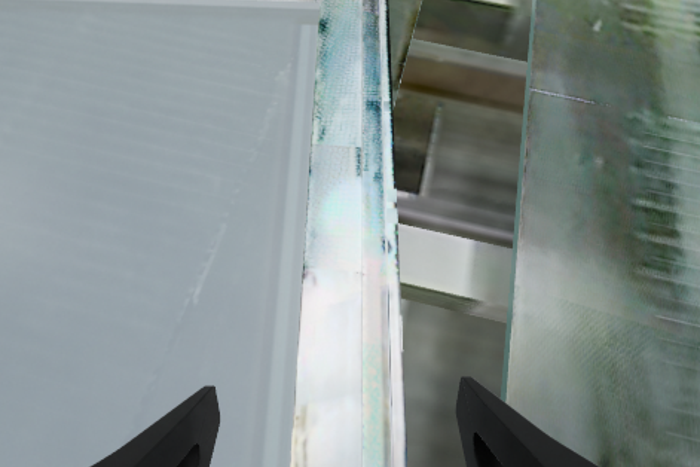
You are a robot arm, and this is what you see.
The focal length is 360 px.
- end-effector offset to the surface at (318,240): left by 0.9 cm, then up by 2.8 cm, then forward by 5.5 cm
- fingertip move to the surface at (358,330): right by 0.7 cm, then up by 0.2 cm, then forward by 2.9 cm
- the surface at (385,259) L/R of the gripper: right
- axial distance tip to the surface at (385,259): 6.0 cm
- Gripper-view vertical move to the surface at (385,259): up
